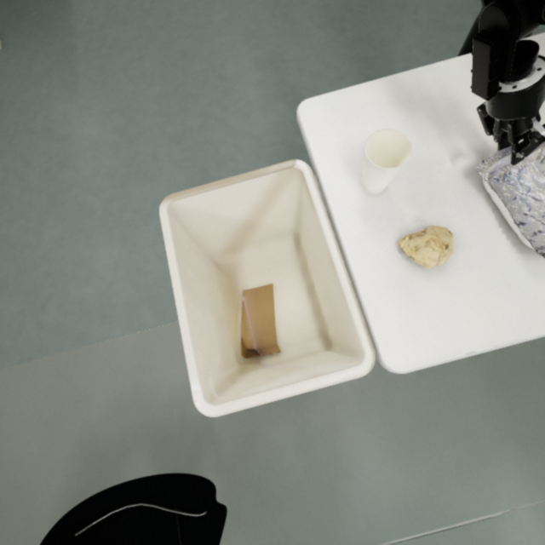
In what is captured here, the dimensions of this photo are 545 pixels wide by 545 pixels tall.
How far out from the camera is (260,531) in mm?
1135

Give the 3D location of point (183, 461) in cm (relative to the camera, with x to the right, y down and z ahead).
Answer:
(-34.1, 72.5, 121.6)

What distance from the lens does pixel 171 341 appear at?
1342 millimetres

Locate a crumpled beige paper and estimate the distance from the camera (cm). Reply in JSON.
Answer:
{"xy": [436, 252], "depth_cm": 54.1}

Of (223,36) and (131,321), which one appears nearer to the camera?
(131,321)

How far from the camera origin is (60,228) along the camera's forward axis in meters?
1.530

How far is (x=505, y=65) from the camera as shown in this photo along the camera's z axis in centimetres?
41.5

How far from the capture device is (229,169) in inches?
60.48

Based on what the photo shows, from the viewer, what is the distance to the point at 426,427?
1.177m

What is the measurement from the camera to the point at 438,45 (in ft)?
5.327

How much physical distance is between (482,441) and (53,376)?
5.603ft

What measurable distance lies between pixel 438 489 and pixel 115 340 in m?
1.371

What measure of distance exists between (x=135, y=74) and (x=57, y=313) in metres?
1.329

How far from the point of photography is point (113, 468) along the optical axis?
1.231 meters

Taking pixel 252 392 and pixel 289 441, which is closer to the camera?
pixel 252 392

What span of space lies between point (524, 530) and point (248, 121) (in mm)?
1971

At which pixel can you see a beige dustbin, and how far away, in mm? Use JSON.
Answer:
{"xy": [288, 216], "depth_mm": 828}

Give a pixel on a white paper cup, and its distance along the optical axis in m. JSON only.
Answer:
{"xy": [377, 147], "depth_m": 0.574}

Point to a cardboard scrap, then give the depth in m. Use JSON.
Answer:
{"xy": [254, 330], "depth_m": 0.885}

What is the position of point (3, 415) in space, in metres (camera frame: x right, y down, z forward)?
(-1.115, 0.596, 1.319)

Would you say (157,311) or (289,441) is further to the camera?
(157,311)
